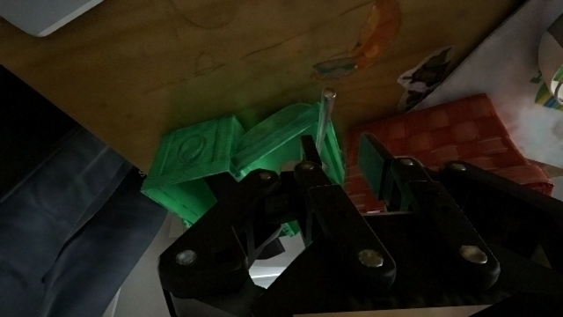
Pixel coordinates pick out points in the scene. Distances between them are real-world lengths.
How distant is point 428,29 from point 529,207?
137 millimetres

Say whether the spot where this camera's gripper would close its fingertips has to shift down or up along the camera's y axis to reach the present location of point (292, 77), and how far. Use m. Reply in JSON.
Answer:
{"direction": "up", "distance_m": 0.054}

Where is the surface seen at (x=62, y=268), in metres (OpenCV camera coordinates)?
(-0.296, 0.148, 0.397)

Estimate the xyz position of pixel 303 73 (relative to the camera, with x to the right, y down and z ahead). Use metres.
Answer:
(0.016, -0.062, 0.214)

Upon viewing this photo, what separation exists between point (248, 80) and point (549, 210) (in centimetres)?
18.1

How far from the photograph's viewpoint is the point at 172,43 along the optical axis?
0.621 ft

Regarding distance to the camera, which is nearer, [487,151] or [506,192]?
[506,192]

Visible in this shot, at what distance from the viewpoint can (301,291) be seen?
0.071 m

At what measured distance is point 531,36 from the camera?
18.7 centimetres

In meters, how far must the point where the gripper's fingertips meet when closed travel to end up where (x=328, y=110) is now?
0.028

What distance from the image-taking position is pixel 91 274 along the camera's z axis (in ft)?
1.403

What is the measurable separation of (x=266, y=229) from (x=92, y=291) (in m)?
0.429

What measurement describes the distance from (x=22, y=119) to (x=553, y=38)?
2.327 ft

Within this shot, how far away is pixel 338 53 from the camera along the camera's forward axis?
0.201m

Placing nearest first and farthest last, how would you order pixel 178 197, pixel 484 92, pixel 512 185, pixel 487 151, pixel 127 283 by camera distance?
1. pixel 512 185
2. pixel 487 151
3. pixel 484 92
4. pixel 178 197
5. pixel 127 283

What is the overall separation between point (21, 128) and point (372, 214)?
2.116 ft

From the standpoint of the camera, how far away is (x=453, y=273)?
0.229ft

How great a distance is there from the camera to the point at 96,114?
0.781ft

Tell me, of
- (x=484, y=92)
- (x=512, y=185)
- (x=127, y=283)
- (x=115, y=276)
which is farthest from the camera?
(x=127, y=283)

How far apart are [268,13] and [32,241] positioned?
0.331m

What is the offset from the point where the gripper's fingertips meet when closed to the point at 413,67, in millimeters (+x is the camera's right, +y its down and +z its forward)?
(65, -61, 44)

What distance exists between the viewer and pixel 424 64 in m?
0.212

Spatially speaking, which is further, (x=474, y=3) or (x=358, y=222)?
(x=474, y=3)

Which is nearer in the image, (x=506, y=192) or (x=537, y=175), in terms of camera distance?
(x=506, y=192)

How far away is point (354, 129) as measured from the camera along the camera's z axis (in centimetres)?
25.8

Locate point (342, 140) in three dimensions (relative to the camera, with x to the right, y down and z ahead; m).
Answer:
(0.058, -0.017, 0.280)

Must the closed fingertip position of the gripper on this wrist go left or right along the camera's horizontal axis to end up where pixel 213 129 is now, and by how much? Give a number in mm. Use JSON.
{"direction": "left", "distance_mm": 87}
